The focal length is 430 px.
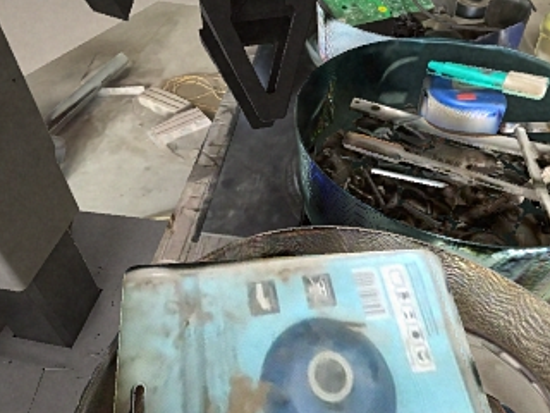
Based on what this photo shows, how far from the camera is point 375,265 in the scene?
28.9cm

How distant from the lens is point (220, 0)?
0.218m

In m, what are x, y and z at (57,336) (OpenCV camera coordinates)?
(-0.375, 0.215, 0.717)

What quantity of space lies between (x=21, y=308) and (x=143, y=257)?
0.833 ft

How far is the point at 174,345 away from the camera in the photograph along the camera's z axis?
0.254 meters

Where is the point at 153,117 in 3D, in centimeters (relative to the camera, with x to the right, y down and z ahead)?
(-50.2, -36.7, 166.2)

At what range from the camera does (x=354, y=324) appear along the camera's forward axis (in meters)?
0.271

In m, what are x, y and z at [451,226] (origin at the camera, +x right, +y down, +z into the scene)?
(0.154, 0.014, 0.409)

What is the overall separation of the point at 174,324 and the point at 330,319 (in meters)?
0.094

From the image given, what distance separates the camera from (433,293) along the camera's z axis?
0.936 ft

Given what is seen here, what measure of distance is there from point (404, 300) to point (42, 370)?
0.677 metres

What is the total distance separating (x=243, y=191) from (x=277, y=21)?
0.635 feet

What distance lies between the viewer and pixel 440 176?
1.482ft

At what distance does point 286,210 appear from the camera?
41.8cm

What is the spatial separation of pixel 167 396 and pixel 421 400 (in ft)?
0.459

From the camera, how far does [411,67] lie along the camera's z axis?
507 millimetres

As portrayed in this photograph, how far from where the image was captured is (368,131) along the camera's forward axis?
50.6 centimetres
